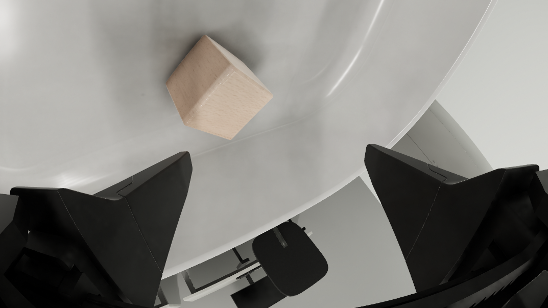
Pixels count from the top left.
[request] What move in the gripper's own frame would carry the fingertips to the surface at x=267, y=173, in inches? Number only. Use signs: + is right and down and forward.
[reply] [0, 3, 4]
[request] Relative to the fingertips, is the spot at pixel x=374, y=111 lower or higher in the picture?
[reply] higher
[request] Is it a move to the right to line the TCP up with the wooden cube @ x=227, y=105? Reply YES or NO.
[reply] NO
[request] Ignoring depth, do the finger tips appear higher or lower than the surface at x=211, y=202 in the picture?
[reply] higher
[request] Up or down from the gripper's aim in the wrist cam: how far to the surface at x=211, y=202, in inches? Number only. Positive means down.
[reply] 3
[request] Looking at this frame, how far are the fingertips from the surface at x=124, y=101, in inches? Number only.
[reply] 5
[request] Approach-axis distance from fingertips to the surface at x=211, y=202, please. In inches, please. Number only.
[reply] 2
